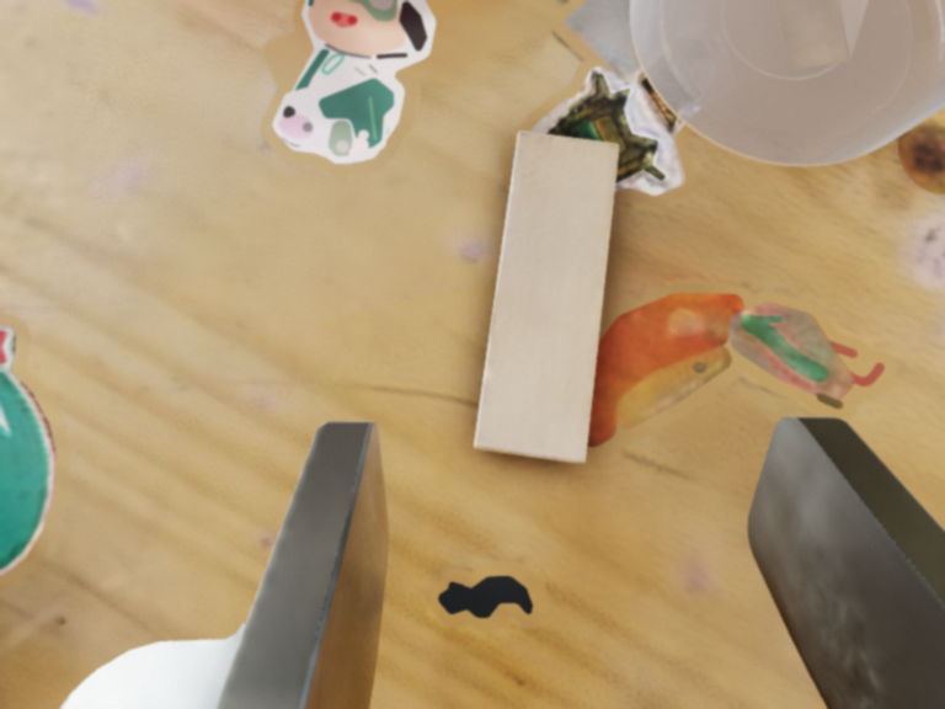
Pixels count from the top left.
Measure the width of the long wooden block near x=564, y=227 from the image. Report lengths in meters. That'd be about 0.024 m.
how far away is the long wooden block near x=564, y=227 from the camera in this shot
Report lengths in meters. 0.139 m, roughly.
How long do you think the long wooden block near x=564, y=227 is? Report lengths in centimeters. I make the long wooden block near x=564, y=227 about 7.5 cm.
